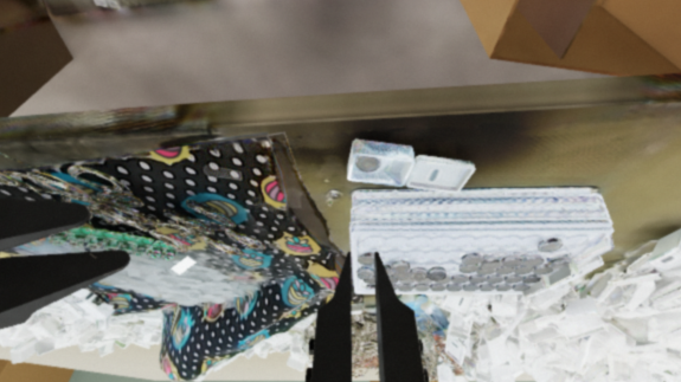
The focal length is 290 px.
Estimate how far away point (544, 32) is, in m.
0.513
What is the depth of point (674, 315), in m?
0.225
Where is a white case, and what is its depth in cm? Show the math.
Pixel: (456, 170)
Edge pixels: (349, 159), (472, 174)
Span in pixels = sqrt((472 - 349)**2 + (174 - 159)**2) = 124 px
Real span ~ 5.6 cm
Depth = focal length * real span / span in pixels = 290 * 5.6 / 124 = 13.1 cm
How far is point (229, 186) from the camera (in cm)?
14.8
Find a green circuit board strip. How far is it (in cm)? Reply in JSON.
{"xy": [102, 238], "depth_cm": 17.8}
